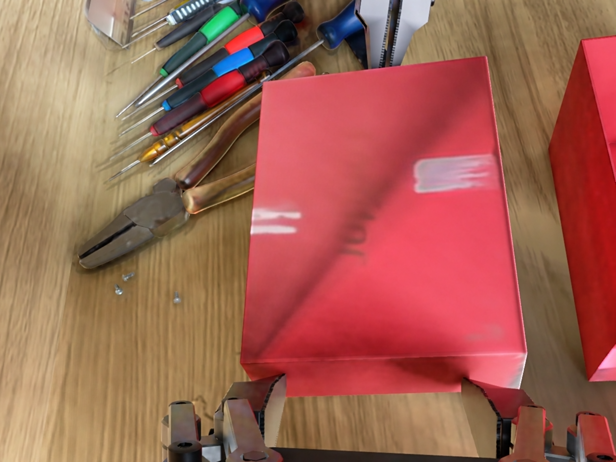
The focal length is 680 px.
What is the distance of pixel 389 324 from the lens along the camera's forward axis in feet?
0.755

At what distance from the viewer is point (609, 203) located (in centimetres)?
26.3

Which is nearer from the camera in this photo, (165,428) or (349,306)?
(165,428)

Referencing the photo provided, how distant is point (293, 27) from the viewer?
0.439m

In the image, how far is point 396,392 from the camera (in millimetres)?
251

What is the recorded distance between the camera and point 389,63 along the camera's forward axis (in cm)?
29.8

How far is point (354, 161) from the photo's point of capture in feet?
0.878

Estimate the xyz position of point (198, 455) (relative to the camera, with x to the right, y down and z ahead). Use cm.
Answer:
(-2.0, 4.2, 12.7)

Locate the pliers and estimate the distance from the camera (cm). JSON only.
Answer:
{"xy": [177, 210], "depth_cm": 38.7}

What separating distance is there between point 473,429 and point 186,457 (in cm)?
11.6

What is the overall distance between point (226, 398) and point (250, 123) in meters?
0.263

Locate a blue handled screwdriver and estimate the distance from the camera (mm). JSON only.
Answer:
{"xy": [261, 8], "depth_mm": 449}

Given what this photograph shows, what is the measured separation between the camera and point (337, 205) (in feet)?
0.849

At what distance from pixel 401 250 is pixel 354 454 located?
0.105 metres

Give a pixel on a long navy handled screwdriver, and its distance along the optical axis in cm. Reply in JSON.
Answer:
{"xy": [347, 19], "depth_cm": 42.3}

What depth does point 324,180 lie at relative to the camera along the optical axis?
26.6 centimetres

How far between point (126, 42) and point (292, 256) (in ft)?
0.982

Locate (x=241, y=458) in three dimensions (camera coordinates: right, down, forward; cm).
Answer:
(-1.3, 4.4, 13.3)

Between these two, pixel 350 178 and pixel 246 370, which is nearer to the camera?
pixel 246 370

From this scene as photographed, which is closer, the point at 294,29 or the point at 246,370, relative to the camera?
the point at 246,370
